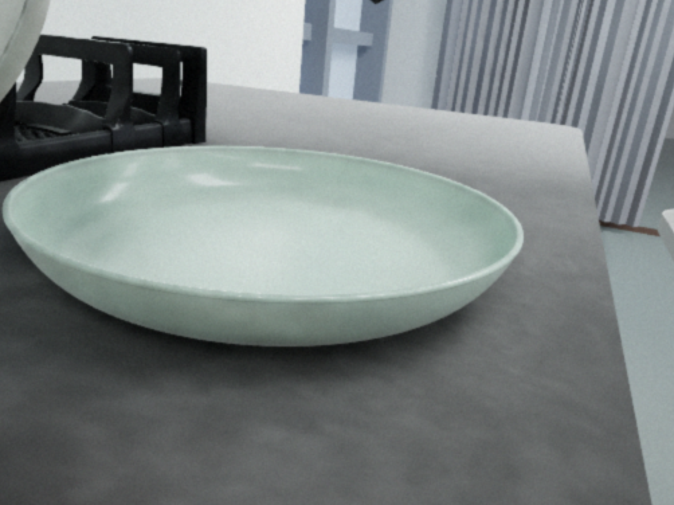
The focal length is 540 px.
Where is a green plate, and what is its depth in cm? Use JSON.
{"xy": [204, 265], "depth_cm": 20.7}
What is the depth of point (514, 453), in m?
0.128
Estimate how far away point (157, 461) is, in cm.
11.7
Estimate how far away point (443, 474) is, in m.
0.119
